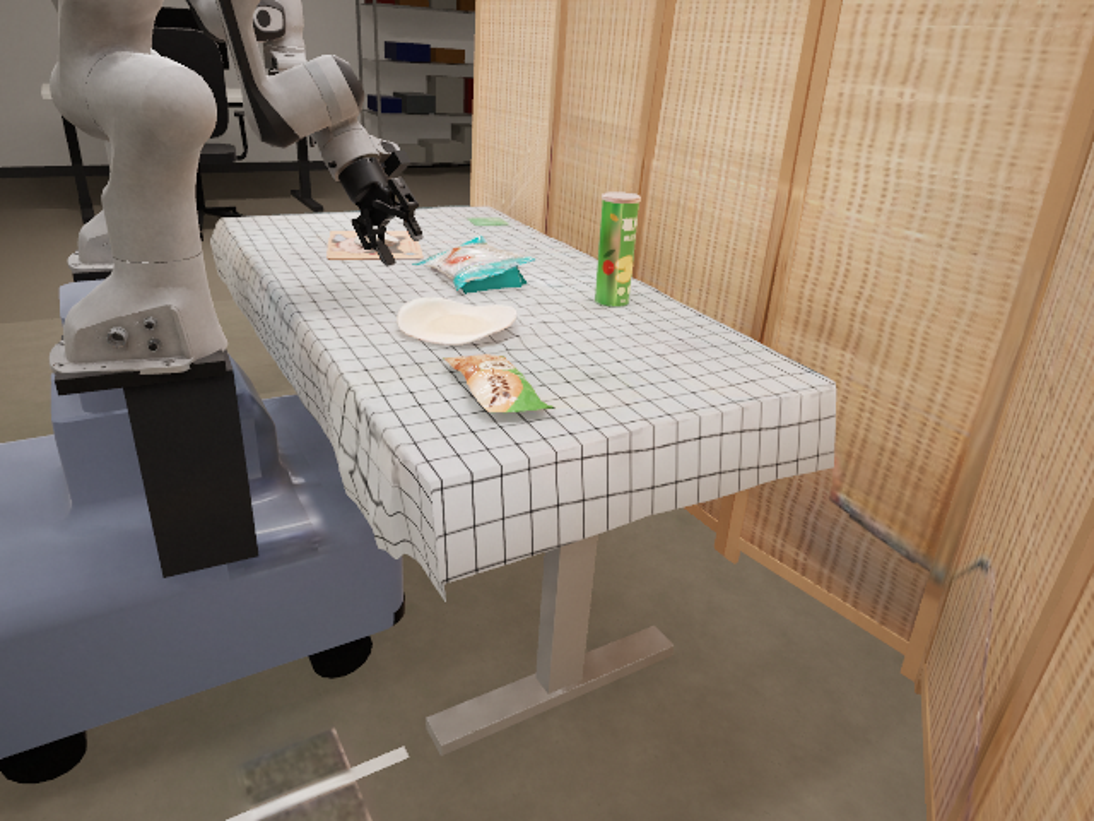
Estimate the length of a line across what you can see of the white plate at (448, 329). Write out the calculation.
Physical size ≈ 18.1 cm
Opposite edges: (396, 316), (503, 328)
Size in pixels = sqrt((503 - 396)^2 + (328 - 316)^2) = 108 px
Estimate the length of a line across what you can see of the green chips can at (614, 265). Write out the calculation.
Physical size ≈ 19.3 cm
Opposite edges: (611, 307), (620, 203)
Size in pixels = sqrt((620 - 611)^2 + (307 - 203)^2) = 104 px
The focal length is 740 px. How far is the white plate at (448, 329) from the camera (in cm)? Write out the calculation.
Distance = focal length * physical size / size in pixels = 740 * 18.1 / 108 = 124.0 cm
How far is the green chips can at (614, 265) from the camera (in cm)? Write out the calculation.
Distance = focal length * physical size / size in pixels = 740 * 19.3 / 104 = 137.3 cm
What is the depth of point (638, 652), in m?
1.559
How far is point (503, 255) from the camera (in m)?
1.487
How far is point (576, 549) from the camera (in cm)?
131.3
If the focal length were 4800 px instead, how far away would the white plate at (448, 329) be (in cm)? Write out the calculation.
Distance = focal length * physical size / size in pixels = 4800 * 18.1 / 108 = 804.4 cm
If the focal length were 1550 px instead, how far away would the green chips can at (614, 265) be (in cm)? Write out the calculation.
Distance = focal length * physical size / size in pixels = 1550 * 19.3 / 104 = 287.6 cm
